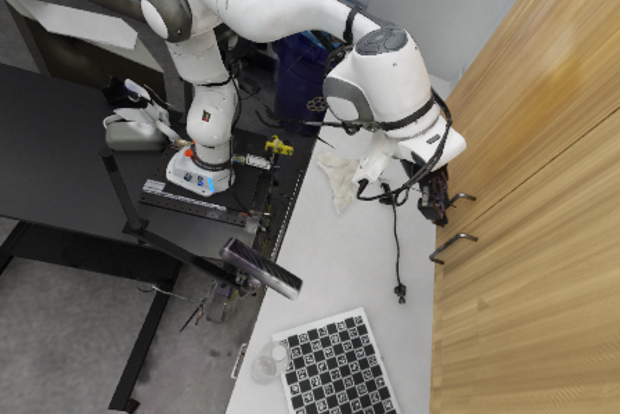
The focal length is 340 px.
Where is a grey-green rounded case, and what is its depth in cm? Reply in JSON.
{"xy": [121, 132], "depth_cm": 116.3}
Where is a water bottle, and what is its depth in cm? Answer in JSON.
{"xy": [263, 363], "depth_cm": 71.9}
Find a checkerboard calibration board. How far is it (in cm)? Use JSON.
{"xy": [349, 391], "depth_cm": 95.6}
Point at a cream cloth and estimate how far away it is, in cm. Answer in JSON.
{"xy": [343, 166], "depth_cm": 135.8}
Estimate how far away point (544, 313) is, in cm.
38.2
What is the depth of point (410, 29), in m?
2.09
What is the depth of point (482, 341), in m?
0.47
